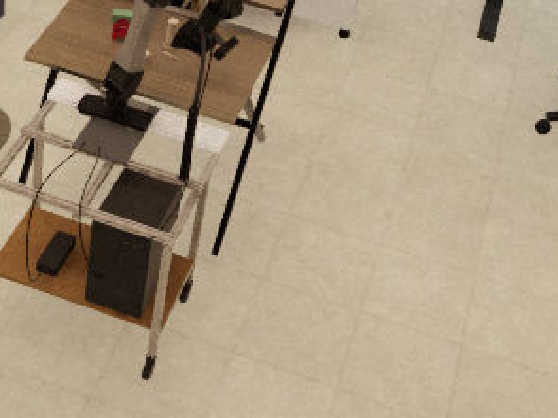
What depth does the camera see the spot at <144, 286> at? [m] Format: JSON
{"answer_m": 2.81}
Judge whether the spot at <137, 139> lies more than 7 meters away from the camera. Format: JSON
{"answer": false}
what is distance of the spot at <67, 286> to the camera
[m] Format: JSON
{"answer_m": 2.93}
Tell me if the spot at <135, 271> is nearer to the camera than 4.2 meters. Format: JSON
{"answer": true}
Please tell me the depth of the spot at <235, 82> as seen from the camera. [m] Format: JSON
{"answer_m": 3.11}
